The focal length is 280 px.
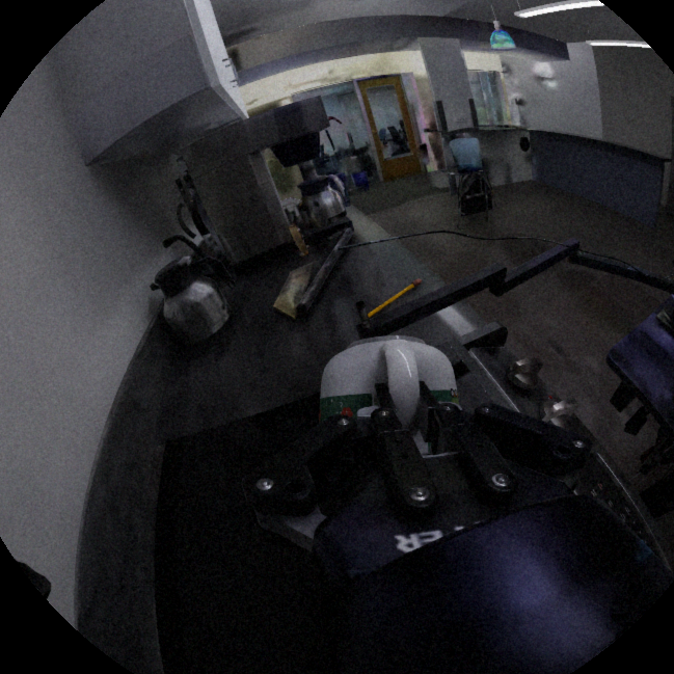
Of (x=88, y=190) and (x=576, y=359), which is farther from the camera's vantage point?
(x=576, y=359)

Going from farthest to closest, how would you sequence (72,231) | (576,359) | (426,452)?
(576,359) > (72,231) > (426,452)

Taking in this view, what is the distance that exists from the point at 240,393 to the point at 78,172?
63.5 centimetres

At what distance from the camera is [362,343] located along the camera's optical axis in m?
0.225

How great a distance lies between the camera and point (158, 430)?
0.453m

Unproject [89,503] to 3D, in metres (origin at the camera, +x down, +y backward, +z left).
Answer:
(0.231, -0.235, 0.344)

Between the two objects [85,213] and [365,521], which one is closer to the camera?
[365,521]

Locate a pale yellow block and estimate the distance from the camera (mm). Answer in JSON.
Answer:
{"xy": [294, 293], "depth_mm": 633}

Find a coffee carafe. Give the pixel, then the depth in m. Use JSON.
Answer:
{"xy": [189, 313], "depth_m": 0.588}

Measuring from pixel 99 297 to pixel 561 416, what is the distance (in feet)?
2.606

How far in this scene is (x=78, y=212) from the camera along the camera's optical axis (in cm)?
38.0

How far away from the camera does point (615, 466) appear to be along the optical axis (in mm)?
208

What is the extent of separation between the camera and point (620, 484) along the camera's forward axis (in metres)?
0.186

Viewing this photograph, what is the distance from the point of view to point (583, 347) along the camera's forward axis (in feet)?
3.998

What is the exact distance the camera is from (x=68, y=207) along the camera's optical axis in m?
0.346

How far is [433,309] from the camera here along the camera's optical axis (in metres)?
0.349

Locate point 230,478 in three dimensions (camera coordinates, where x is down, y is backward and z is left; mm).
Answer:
(195, -339, 149)

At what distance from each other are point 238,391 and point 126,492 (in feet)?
0.899

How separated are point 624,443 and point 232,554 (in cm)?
156.8
